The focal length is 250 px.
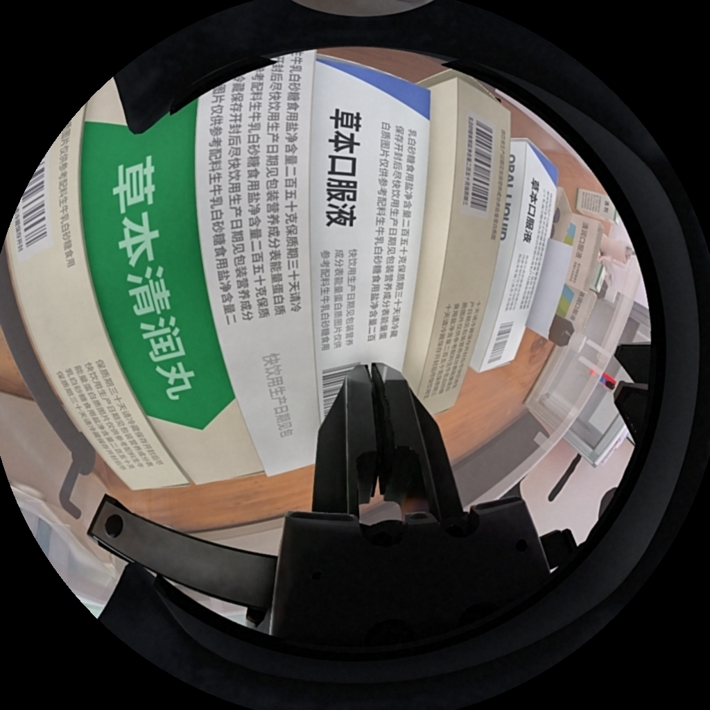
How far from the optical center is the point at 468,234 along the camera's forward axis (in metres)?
0.076

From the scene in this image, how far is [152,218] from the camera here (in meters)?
0.038

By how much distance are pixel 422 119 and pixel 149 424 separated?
5.42 inches

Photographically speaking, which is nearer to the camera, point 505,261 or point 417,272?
point 417,272

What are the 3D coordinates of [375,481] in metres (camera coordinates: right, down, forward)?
(0.006, 0.034, 0.063)

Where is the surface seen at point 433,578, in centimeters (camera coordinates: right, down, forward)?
(0.9, 2.5, 2.0)

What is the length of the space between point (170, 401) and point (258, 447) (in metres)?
0.034

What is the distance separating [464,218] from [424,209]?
0.015 meters

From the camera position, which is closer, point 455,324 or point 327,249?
point 327,249

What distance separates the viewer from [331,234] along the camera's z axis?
7.2 centimetres

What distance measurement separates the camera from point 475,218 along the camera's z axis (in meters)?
0.074

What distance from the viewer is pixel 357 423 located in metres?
0.062

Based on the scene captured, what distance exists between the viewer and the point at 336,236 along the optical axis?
7.3cm

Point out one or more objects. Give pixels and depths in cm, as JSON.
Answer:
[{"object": "thin white medicine box", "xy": [249, 170], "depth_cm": 4.0}]

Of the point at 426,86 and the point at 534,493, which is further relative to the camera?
the point at 534,493

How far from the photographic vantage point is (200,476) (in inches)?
3.21

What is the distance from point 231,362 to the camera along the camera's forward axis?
0.061 metres
